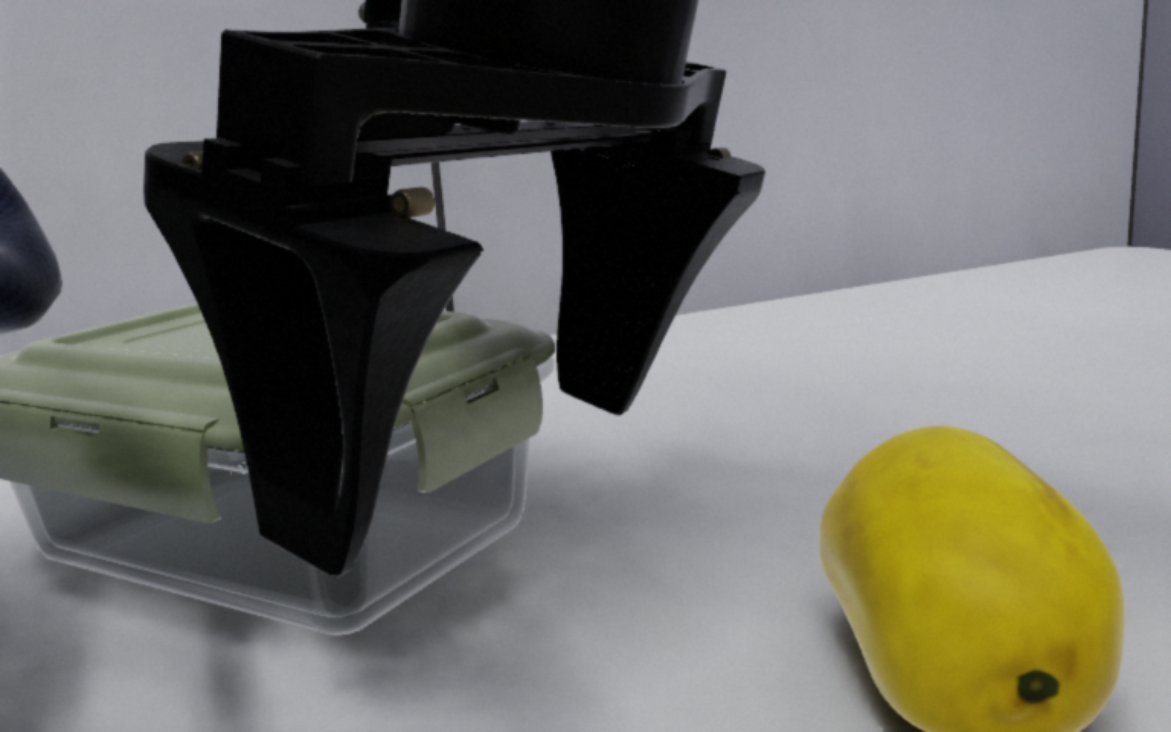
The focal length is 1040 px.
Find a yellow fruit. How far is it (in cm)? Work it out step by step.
Location: (976, 618)
Edge pixels: (858, 641), (1097, 533)
Size in the image = sqrt((1097 - 858)**2 + (641 - 533)**2) = 262 px
True size ~ 4.3 cm
Depth = focal length * true size / size in the image = 1040 * 4.3 / 262 = 17.1 cm
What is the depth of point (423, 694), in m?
0.208
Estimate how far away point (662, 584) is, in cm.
24.9
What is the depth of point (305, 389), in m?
0.180
